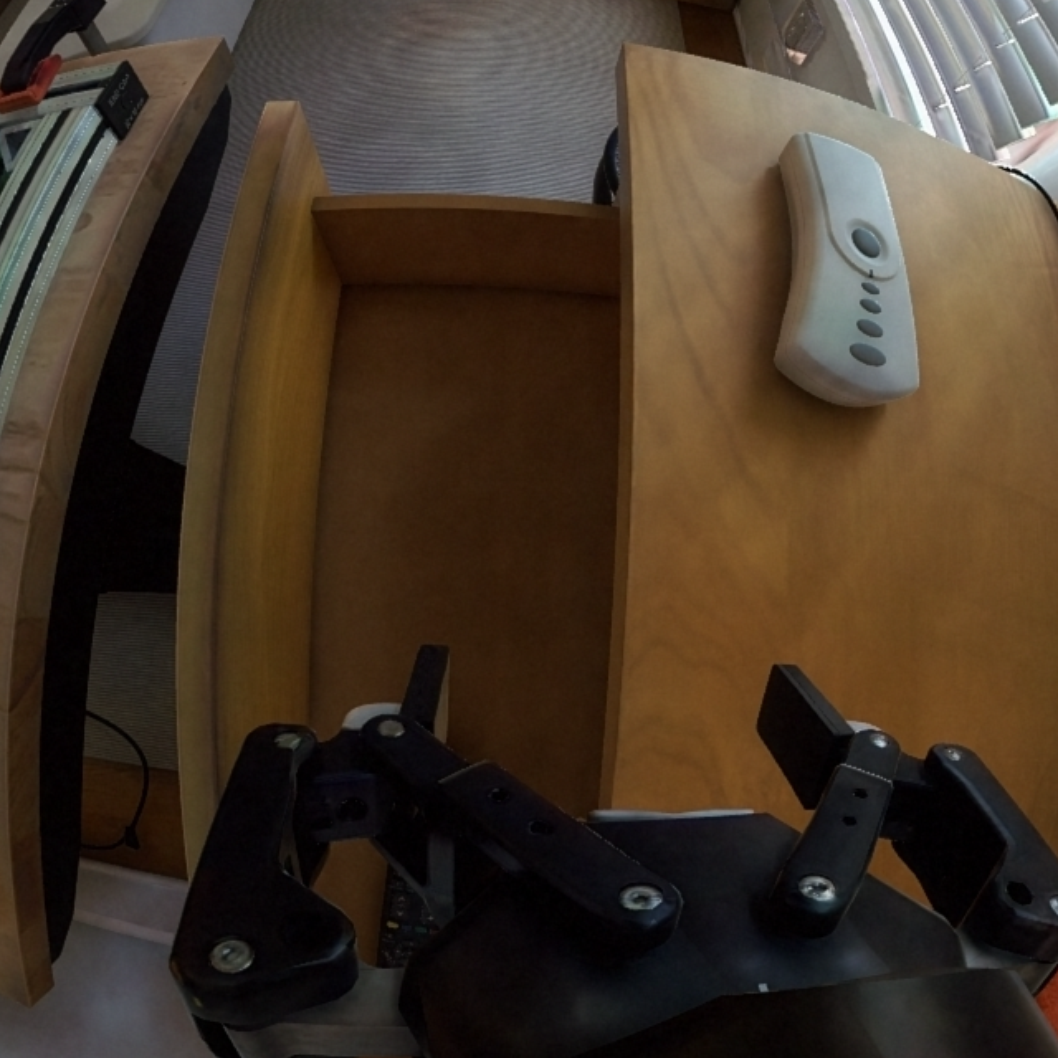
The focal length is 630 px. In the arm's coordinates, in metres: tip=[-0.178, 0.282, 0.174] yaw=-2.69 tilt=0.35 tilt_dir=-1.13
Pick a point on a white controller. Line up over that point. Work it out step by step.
White controller: pixel (852, 351)
Going straight down, the gripper lands at: (530, 626)
Error right in the image ≈ 0.095 m
Error up in the image ≈ 0.120 m
Image right, in the arm's axes = (cos(yaw), sin(yaw)) = (cos(-2.69), sin(-2.69)) = (-0.900, -0.436)
Image up, in the arm's axes = (-sin(yaw), cos(yaw)) = (0.436, -0.900)
Move = error right × image right + error up × image up = 0.095 × (-0.900, -0.436) + 0.120 × (0.436, -0.900) = (-0.033, -0.149) m
Target = tip + move = (-0.178, 0.282) + (-0.033, -0.149) = (-0.211, 0.133) m
Distance to move = √((-0.033)² + (-0.149)²) = 0.153 m
Already lined up (within 0.02 m)? 0.153 ≥ 0.02, so no
